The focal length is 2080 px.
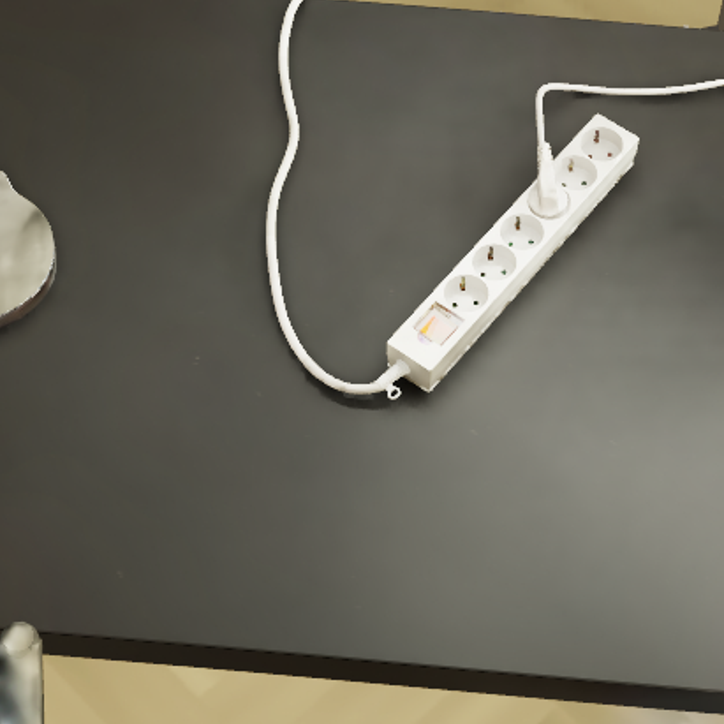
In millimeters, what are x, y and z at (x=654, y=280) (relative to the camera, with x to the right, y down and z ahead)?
(265, -73, 1877)

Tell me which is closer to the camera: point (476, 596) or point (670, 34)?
point (476, 596)

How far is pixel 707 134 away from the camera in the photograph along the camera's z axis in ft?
6.441

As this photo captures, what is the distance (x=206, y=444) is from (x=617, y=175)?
1.517ft

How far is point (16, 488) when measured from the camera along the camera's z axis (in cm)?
176.8

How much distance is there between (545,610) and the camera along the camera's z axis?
5.604 ft

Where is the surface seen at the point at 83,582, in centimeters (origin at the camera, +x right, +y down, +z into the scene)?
(-23.0, 18.2, 172.3)

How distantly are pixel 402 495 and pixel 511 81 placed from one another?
0.462m

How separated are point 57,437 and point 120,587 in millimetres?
155

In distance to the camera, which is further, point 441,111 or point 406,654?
point 441,111

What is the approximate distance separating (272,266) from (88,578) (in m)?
0.334

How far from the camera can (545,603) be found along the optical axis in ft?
5.614

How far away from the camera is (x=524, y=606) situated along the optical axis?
1710 mm

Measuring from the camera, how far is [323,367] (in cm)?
183.0

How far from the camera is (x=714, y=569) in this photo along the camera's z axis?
1727mm

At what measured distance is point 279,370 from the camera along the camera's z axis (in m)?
1.828

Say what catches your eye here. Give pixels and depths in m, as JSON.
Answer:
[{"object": "white power strip cable", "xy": [270, 235], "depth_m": 1.884}]

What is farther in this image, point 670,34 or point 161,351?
point 670,34
